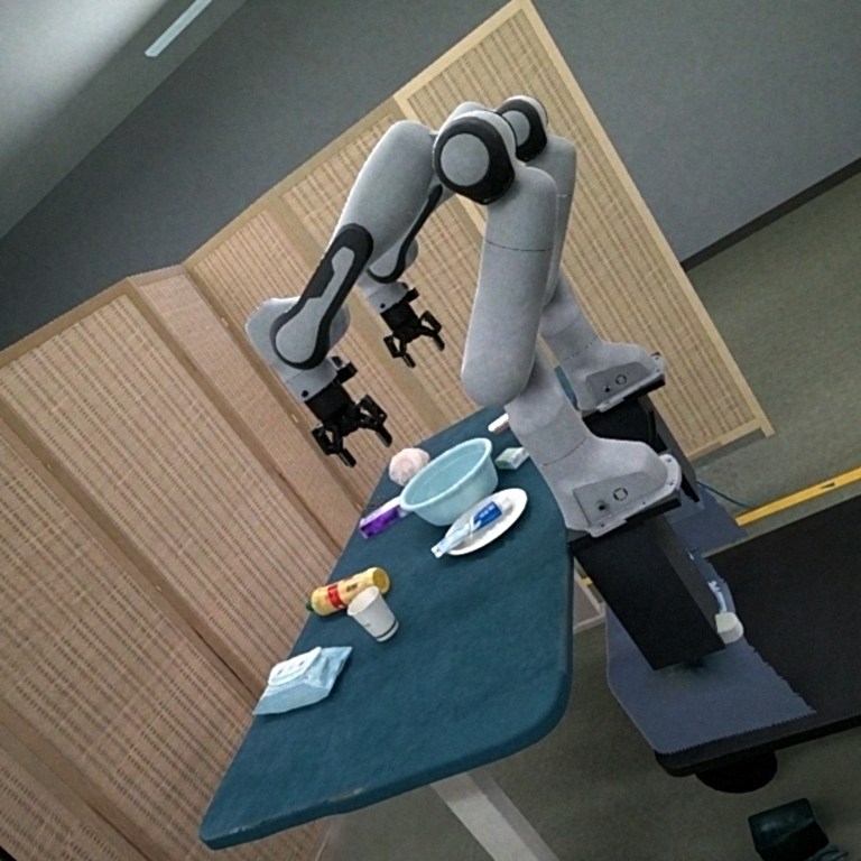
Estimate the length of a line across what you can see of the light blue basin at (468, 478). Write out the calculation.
Actual size: about 21.1 cm
Opposite edges: (415, 512), (489, 457)
Size in the image = sqrt((489 - 415)^2 + (512 - 457)^2) = 92 px
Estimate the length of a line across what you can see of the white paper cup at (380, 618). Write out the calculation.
Actual size: about 10.2 cm
Opposite edges: (357, 595), (393, 632)
Size in the image = sqrt((393 - 357)^2 + (632 - 595)^2) = 52 px
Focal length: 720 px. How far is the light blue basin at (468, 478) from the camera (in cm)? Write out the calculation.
Depth = focal length * actual size / size in the image = 720 * 21.1 / 92 = 165.1 cm
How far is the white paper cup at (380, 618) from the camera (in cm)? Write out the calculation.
Depth = focal length * actual size / size in the image = 720 * 10.2 / 52 = 141.2 cm
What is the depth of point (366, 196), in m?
1.09
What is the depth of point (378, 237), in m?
1.10
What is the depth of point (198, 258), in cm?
261.8
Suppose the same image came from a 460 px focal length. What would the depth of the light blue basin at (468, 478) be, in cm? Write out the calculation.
Depth = focal length * actual size / size in the image = 460 * 21.1 / 92 = 105.5 cm
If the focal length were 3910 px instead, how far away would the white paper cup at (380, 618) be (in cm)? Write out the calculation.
Depth = focal length * actual size / size in the image = 3910 * 10.2 / 52 = 767.0 cm
